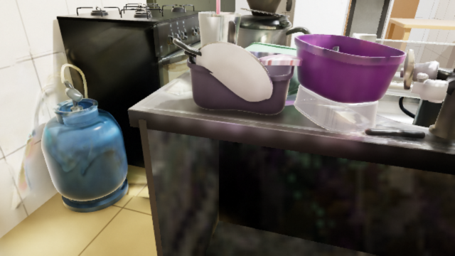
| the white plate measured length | 13.6 centimetres |
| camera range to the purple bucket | 38.9 centimetres |
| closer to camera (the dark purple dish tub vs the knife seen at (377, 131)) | the knife |
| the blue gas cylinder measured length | 56.4 centimetres |
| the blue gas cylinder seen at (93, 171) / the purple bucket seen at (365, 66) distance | 124.6 centimetres |
